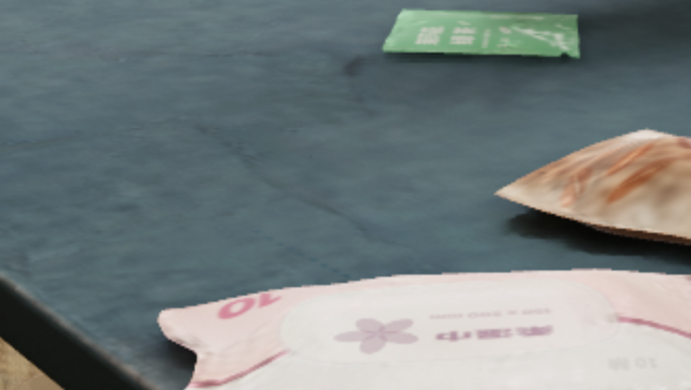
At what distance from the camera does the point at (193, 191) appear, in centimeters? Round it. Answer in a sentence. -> I'd estimate 70cm.
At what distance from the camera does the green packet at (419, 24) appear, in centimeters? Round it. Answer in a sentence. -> I'd estimate 94cm.
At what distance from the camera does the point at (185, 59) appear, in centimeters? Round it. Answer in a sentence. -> I'd estimate 90cm.
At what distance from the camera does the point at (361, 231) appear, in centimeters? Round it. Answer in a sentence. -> I'd estimate 66cm.
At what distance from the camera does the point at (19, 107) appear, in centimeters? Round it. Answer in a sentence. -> I'd estimate 82cm.
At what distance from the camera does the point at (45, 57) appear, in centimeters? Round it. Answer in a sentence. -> I'd estimate 90cm.
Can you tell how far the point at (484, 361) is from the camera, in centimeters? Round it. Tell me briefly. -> Maybe 51cm.
